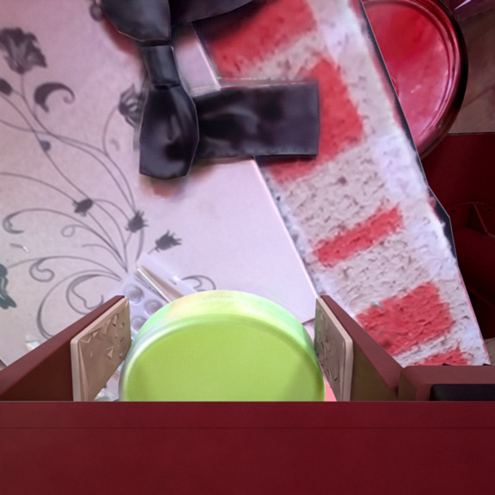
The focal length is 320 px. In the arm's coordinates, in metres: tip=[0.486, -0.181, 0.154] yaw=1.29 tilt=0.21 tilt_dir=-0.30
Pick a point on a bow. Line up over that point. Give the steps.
Bow: pixel (167, 117)
Going straight down, the gripper lands at: (235, 225)
Error right in the image: about -0.044 m
Error up in the image: about 0.081 m
Image right, in the arm's axes = (cos(yaw), sin(yaw)) = (cos(1.29), sin(1.29)) = (0.277, 0.961)
Image up, in the arm's axes = (-sin(yaw), cos(yaw)) = (-0.961, 0.277)
Move = error right * image right + error up * image up = -0.044 * (0.277, 0.961) + 0.081 * (-0.961, 0.277) = (-0.090, -0.020) m
Target = tip + move = (0.486, -0.181) + (-0.090, -0.020) = (0.396, -0.201) m
Length of the move = sqrt((-0.090)^2 + (-0.020)^2) = 0.092 m
Lined up before the move (within 0.02 m)? 0.092 >= 0.02, so no
